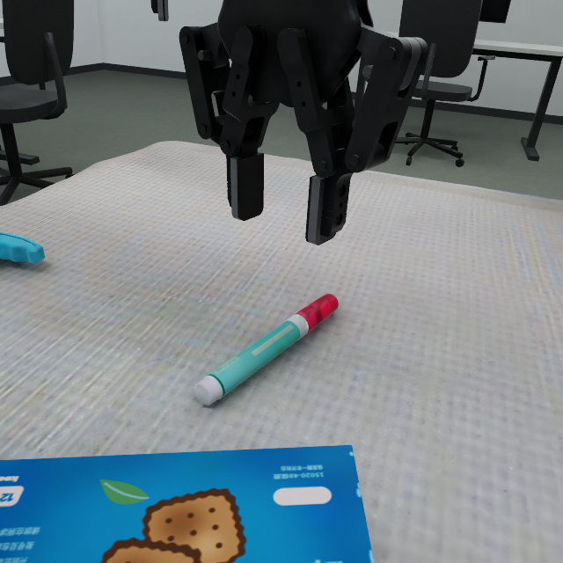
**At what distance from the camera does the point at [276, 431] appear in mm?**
297

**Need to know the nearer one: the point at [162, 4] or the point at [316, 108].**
point at [316, 108]

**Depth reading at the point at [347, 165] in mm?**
238

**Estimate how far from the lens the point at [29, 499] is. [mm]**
185

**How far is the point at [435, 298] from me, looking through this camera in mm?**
445

